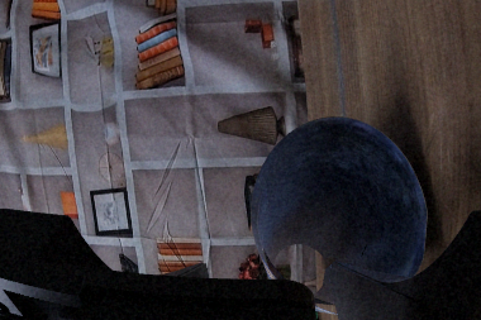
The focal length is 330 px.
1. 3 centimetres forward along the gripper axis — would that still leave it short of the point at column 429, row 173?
Yes
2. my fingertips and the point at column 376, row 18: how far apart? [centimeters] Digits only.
20.5
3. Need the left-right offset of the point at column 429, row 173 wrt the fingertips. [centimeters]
right by 10.1
